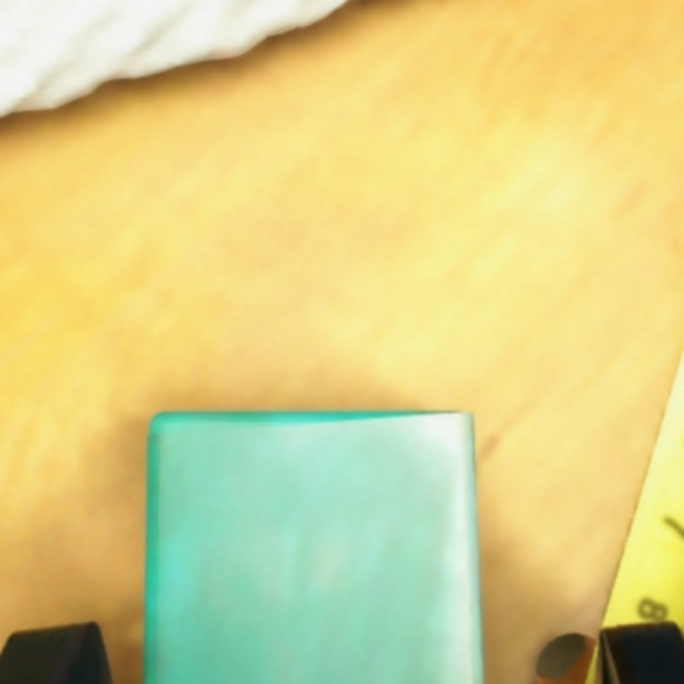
Prompt: Determine the distance from the teal block at (303, 599) to the point at (548, 82). Give it in inches.
Response: about 2.9 inches

Prompt: Along the viewing direction, how far away is the teal block at (303, 599) in inches?
Response: about 3.2 inches

Prompt: distance the point at (627, 307) and the point at (649, 370)
Give it in inches.
Response: about 0.3 inches

Prompt: Is the point at (421, 414) nearer the camera than the point at (649, 370), or is it the reverse?
Response: the point at (421, 414)

